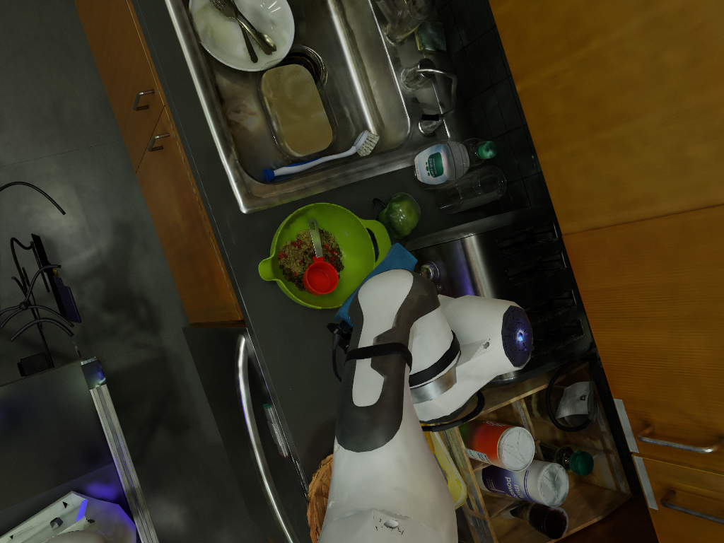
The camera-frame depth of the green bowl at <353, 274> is 1139 mm.
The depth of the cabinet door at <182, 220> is 1402 mm.
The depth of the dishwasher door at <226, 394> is 1487 mm.
